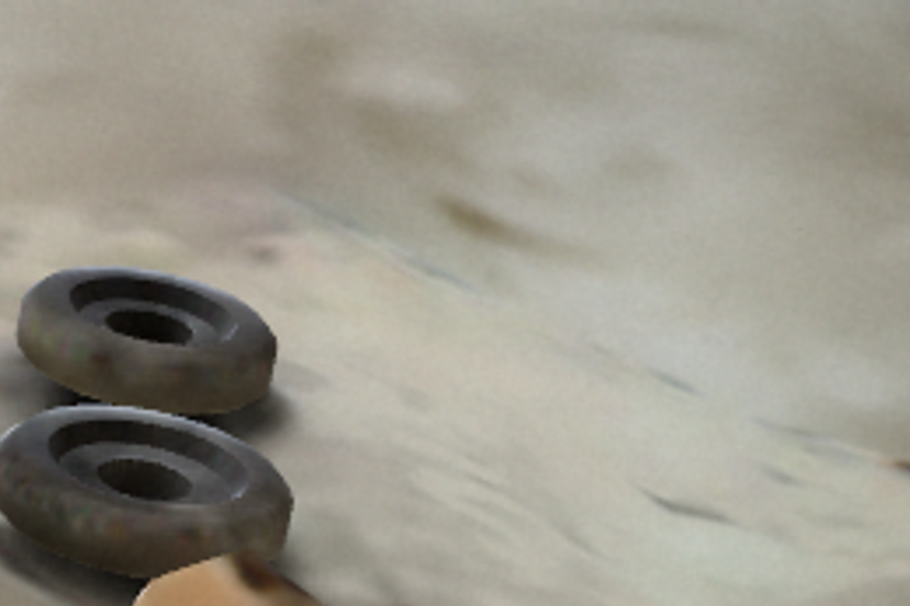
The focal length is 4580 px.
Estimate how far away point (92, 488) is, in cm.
43.0
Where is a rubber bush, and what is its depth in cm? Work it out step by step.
Pixel: (120, 317)
Edge pixels: (17, 318), (275, 361)
Span in the image = √((275 - 17)² + (361 - 318)²) = 262 px
Real span ≈ 2.7 cm
Depth = focal length · real span / span in the image = 4580 · 2.7 / 262 = 47.2 cm
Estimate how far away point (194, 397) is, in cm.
46.5
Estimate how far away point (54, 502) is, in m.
0.428
